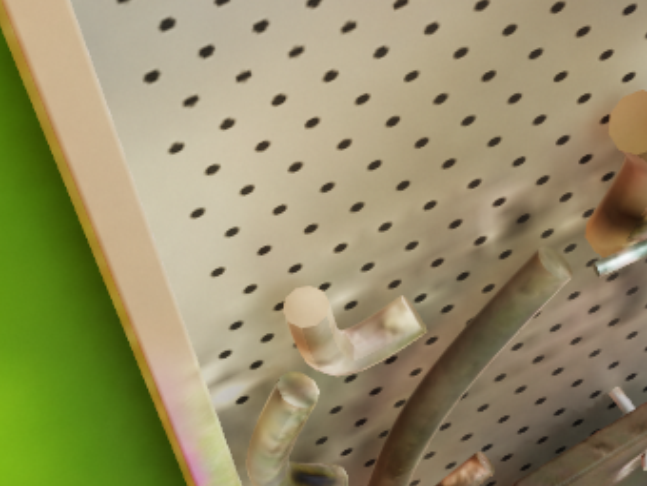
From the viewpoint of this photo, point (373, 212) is 0.686 metres away.
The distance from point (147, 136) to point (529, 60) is 0.120 metres.
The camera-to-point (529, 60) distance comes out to 0.656 metres.
